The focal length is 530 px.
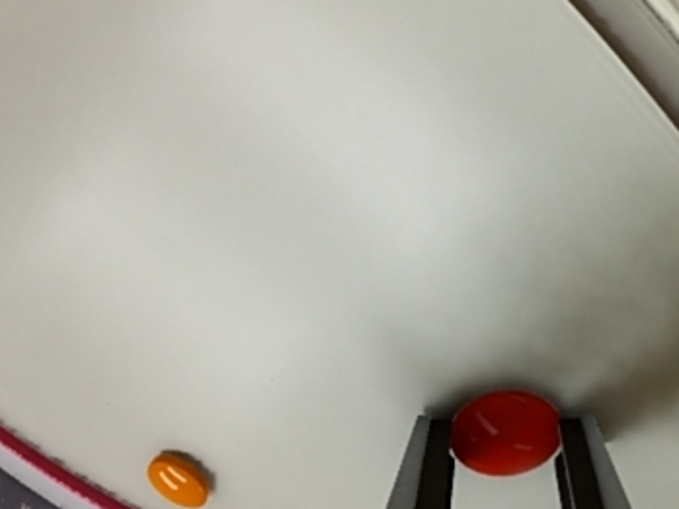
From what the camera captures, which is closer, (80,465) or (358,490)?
(358,490)

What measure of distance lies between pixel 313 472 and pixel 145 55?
161mm

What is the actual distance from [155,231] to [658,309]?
16.2 cm

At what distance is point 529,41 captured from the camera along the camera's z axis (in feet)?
0.390

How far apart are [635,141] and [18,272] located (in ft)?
0.751

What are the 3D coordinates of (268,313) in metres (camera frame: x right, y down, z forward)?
(-0.023, 0.019, 0.172)

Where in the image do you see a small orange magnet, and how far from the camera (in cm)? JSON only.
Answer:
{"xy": [180, 472], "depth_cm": 21.0}

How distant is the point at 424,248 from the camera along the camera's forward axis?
149mm

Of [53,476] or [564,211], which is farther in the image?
[53,476]

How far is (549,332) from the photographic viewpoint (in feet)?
0.493

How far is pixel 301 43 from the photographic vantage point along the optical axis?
0.441 ft

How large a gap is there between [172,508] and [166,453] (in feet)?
0.141

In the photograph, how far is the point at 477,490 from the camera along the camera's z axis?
0.609 ft

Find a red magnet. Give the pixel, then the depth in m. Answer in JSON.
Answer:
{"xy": [516, 424], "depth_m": 0.156}

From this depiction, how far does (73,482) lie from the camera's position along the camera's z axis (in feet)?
0.809

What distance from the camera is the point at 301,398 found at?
0.185m

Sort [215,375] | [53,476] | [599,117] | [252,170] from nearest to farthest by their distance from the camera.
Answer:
[599,117], [252,170], [215,375], [53,476]

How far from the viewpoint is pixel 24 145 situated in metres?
0.172

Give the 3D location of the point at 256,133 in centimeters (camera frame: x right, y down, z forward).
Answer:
(-2.4, -3.4, 14.8)
